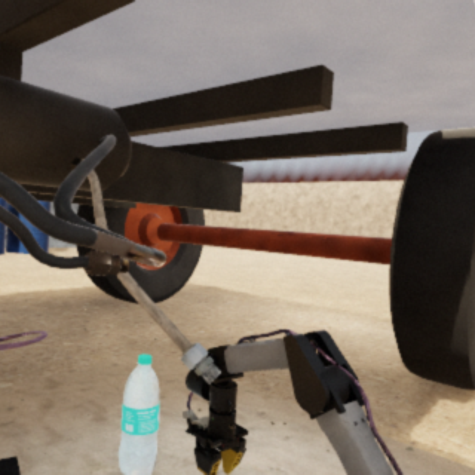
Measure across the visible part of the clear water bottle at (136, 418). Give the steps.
Real span ≈ 8.1 cm
Endpoints: (122, 418), (158, 419)
Apparent span = √((158 - 122)² + (419 - 418)²) = 36 px
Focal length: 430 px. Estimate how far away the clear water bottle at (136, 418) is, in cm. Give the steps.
Depth = focal length × real span / apparent span = 430 × 8.1 / 36 = 96.8 cm
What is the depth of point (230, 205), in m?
2.030
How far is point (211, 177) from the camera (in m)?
1.910
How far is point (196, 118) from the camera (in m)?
1.210
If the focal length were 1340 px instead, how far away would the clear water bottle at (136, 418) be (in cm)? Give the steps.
Depth = focal length × real span / apparent span = 1340 × 8.1 / 36 = 301.5 cm
